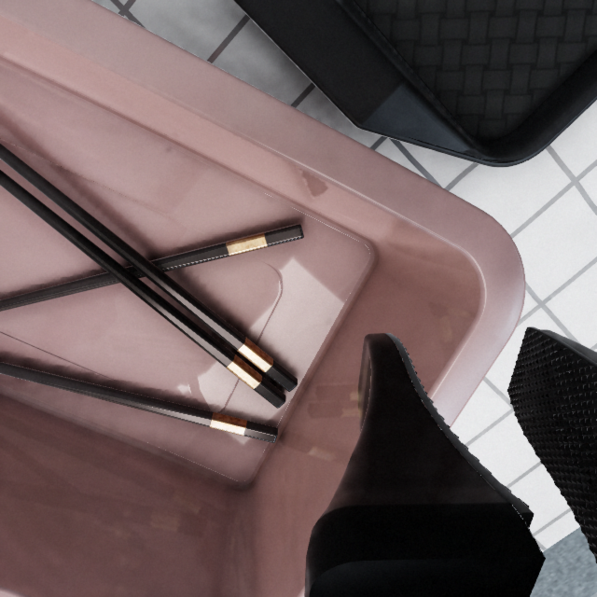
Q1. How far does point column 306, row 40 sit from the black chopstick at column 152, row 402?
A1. 19.0 cm

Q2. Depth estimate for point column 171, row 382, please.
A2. 26.1 cm

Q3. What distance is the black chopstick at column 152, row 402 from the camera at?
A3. 25.6 cm

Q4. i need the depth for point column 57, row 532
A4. 21.8 cm

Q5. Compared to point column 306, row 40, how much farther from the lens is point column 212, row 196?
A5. 4.8 cm

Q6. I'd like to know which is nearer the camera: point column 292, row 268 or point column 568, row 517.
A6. Point column 292, row 268

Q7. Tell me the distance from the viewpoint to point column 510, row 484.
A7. 28.1 cm

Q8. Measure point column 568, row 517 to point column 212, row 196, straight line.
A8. 28.1 cm

